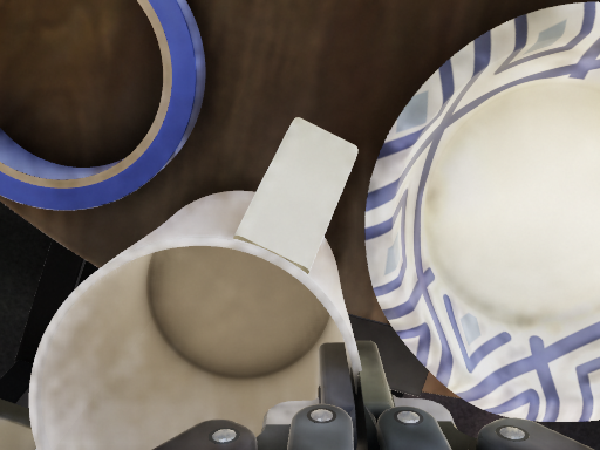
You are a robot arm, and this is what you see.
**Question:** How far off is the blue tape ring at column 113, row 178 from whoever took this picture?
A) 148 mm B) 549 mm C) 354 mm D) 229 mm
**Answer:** D

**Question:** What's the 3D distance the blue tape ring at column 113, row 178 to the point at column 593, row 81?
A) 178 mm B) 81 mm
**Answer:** A

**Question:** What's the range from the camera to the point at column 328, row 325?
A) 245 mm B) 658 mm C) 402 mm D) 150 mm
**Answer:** A

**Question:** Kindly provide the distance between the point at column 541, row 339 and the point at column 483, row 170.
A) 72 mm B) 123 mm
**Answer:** A

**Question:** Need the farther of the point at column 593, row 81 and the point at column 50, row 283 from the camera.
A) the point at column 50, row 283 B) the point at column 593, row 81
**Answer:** A

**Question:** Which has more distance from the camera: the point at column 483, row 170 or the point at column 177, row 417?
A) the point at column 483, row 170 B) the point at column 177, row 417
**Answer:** A

